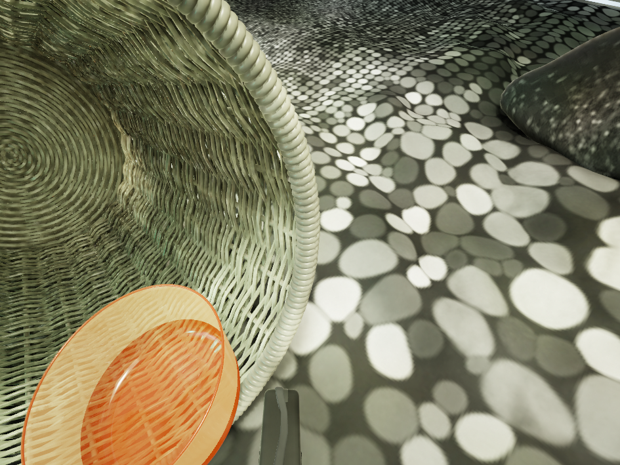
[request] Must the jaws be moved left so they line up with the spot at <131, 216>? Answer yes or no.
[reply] yes
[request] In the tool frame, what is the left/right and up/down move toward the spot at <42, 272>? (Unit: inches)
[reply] left by 8.9 in and down by 2.9 in
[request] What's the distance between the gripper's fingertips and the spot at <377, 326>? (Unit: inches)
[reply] 7.1 in
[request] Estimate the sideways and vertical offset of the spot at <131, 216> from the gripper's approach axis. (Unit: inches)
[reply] left by 6.0 in and down by 1.4 in
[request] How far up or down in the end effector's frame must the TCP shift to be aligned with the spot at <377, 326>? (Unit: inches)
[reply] down by 3.5 in
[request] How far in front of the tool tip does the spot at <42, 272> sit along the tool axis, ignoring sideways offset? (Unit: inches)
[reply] 7.6 in
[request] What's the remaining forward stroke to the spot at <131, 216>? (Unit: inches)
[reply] 9.4 in
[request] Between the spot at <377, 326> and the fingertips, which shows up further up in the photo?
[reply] the spot at <377, 326>
